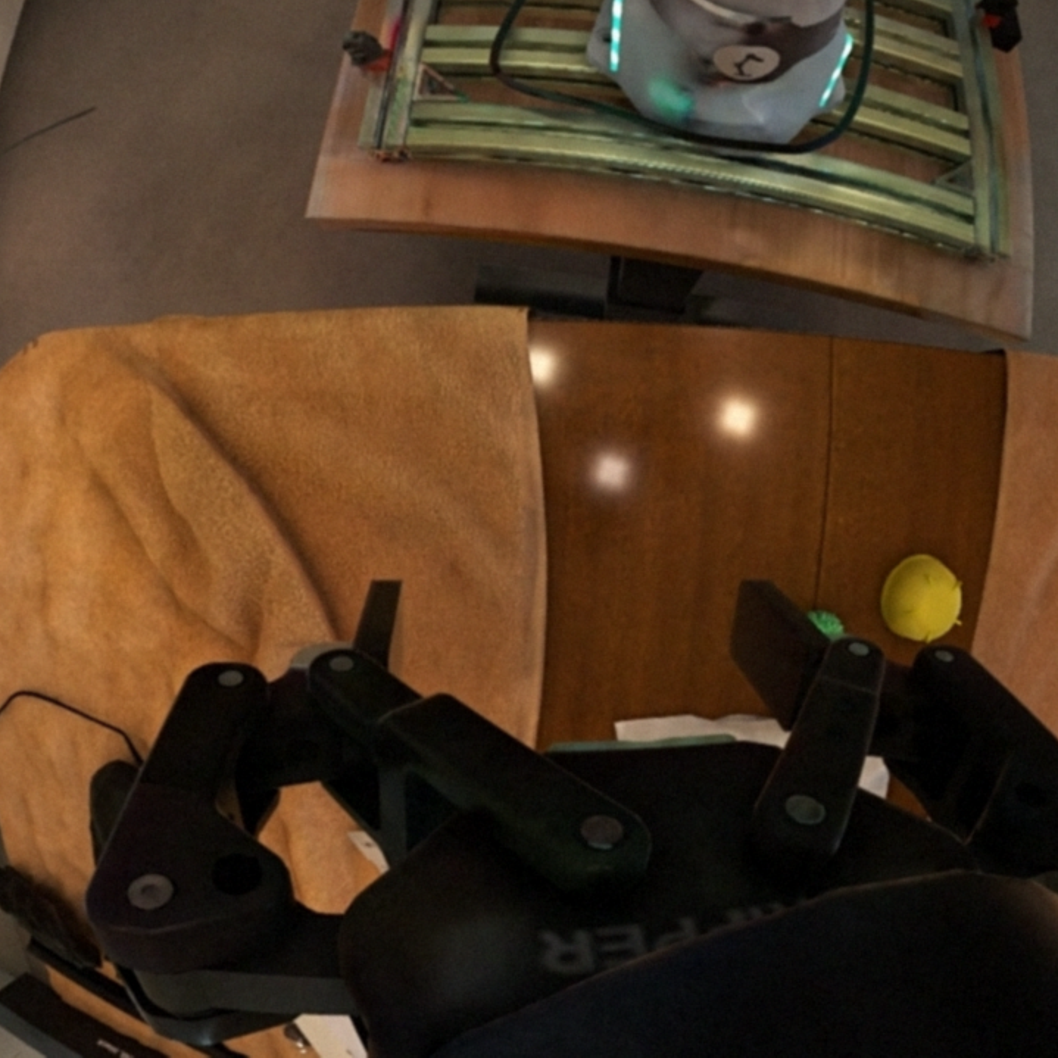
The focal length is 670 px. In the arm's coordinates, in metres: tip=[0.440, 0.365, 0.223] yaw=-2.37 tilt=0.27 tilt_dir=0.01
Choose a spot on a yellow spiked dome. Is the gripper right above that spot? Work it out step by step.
Yellow spiked dome: at (923, 596)
Going straight down, the gripper lands at: (579, 496)
Offset right in the image ≈ 0.237 m
Offset up in the image ≈ -0.056 m
Image right, in the arm's axes = (cos(yaw), sin(yaw)) = (cos(-2.37), sin(-2.37)) = (-0.717, -0.697)
Image up, in the arm's axes = (-sin(yaw), cos(yaw)) = (0.697, -0.717)
Move = offset right × image right + offset up × image up = 0.237 × (-0.717, -0.697) + (-0.056) × (0.697, -0.717) = (-0.209, -0.125) m
New position = tip + move = (0.440, 0.365) + (-0.209, -0.125) = (0.231, 0.240) m
Distance to move = √((-0.209)² + (-0.125)²) = 0.244 m
Lined up (within 0.02 m)? 0.244 ≥ 0.02, so no
